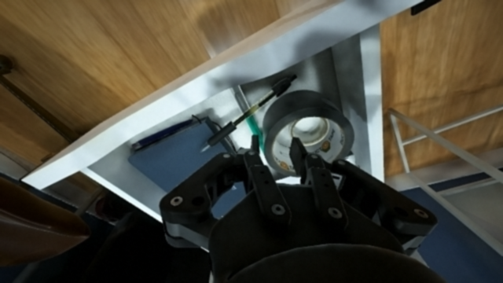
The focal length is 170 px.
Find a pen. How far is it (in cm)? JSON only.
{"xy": [279, 88], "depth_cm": 17.9}
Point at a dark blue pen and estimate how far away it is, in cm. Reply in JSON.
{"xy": [164, 132], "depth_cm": 22.3}
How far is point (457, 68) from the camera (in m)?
0.651
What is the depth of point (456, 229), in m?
0.750
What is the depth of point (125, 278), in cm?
84.7
